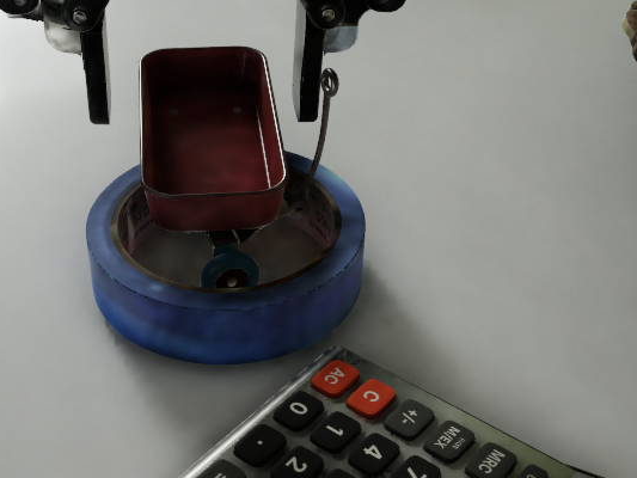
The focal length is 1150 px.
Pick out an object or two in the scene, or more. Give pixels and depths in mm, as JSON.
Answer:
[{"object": "red toy wagon", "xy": [189, 122], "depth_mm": 446}]

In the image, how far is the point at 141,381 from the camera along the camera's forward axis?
0.374 m

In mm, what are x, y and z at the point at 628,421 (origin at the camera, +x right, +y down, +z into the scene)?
(98, 58, 367)

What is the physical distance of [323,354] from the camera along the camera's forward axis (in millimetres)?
371

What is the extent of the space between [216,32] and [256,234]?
16.1 cm

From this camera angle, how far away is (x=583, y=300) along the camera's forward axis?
0.413m

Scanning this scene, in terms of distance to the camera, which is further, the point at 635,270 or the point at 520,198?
the point at 520,198

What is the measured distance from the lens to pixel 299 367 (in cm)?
38.1

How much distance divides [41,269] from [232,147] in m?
0.084

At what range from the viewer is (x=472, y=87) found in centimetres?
52.8

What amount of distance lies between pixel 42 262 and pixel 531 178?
0.648 ft

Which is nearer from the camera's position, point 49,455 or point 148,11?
point 49,455

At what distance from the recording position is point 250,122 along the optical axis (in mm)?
447

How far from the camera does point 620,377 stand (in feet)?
1.257

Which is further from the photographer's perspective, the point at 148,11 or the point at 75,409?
the point at 148,11

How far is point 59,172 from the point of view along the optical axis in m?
0.464

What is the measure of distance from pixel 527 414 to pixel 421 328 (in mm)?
50

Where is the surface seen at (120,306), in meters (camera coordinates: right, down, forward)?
(-0.066, 0.022, 0.381)
